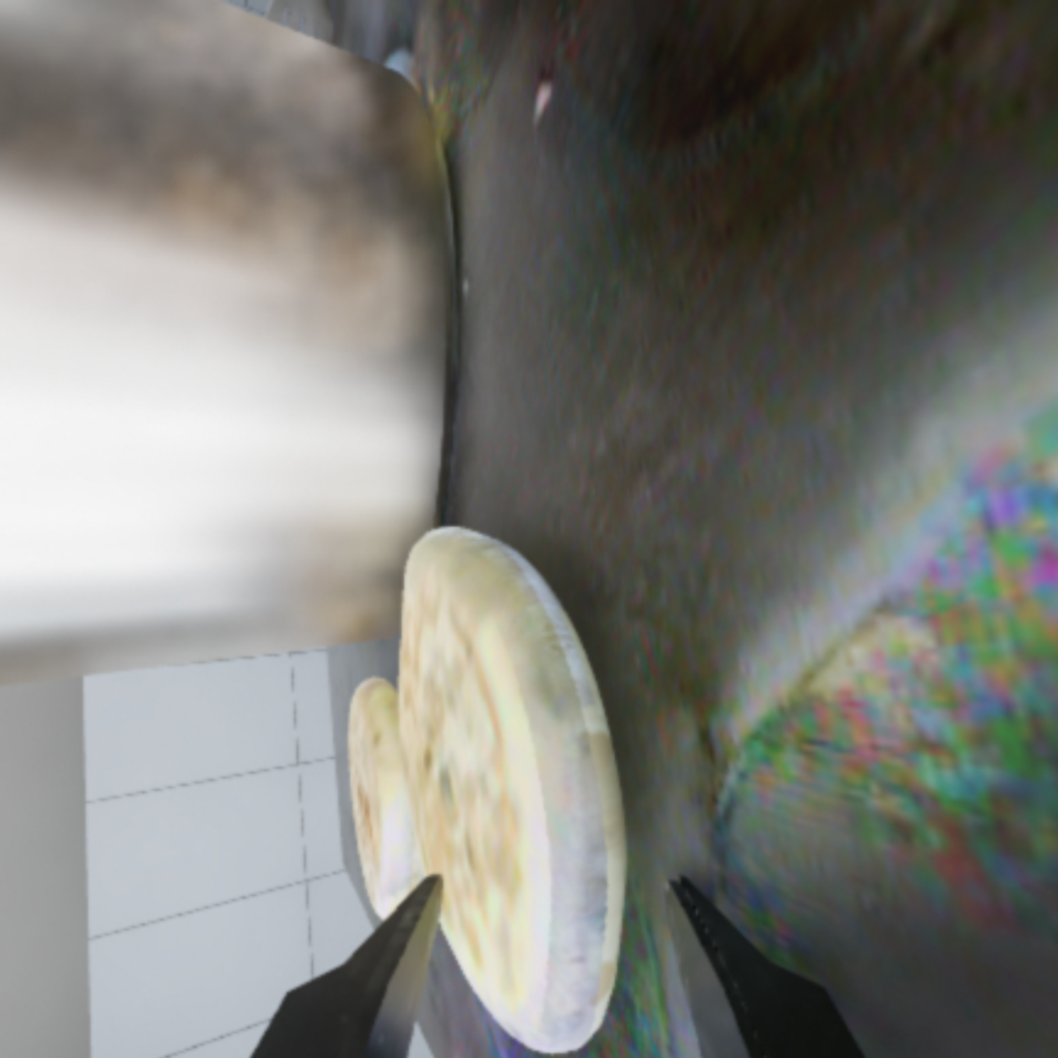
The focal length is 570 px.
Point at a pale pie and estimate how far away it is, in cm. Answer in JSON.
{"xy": [559, 821], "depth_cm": 10.1}
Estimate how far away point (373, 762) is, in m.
0.265
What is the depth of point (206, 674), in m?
1.452
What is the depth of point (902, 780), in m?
0.066
